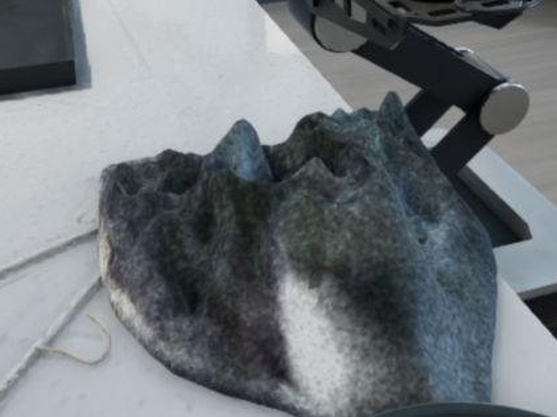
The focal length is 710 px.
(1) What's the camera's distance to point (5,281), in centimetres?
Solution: approximately 30.0 centimetres
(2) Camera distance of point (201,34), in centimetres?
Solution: approximately 52.6 centimetres
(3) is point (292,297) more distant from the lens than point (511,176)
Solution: no
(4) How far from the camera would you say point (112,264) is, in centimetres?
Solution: approximately 28.5 centimetres
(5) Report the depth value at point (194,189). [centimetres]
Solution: approximately 28.8 centimetres
